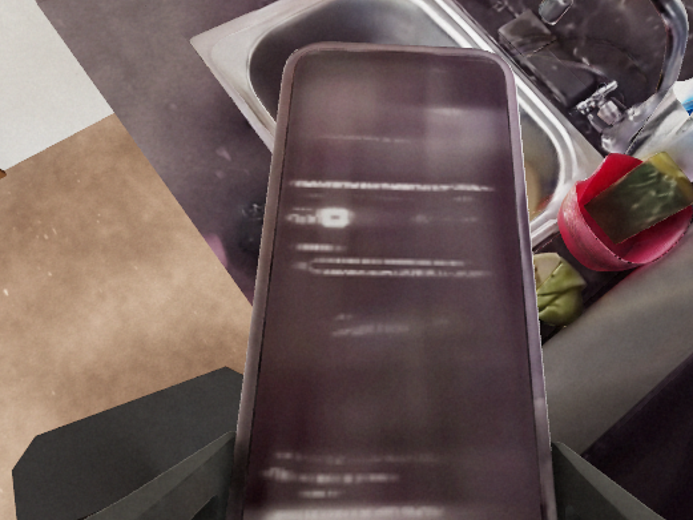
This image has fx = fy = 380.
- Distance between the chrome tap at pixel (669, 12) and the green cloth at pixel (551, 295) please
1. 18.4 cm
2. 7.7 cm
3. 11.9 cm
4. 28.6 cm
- 4. 28.6 cm
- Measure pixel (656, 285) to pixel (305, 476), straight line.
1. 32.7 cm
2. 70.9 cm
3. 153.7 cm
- 1. 32.7 cm
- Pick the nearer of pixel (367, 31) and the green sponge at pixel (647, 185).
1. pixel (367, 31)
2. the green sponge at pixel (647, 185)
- 2. the green sponge at pixel (647, 185)
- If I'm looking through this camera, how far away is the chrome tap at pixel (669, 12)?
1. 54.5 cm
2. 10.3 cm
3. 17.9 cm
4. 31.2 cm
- 4. 31.2 cm
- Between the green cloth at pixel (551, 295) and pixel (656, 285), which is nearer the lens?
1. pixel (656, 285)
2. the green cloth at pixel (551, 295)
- 1. pixel (656, 285)
